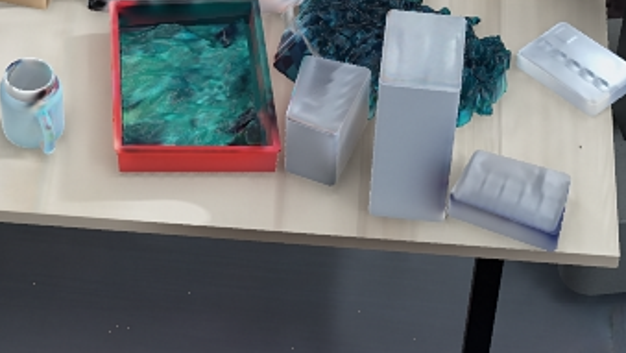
the surface at [294, 48] distance from viewpoint - 323 centimetres
the grey plastic box at [338, 108] depth (from camera) - 304 centimetres
Distance (the grey plastic box at [338, 108], the whitish plastic tray at [543, 60]) - 37 centimetres
the whitish plastic tray at [543, 60] camera distance - 324 centimetres
Euclidean distance the surface at [314, 113] to the surface at [392, 178] - 15 centimetres
the surface at [599, 283] z-depth - 380 centimetres
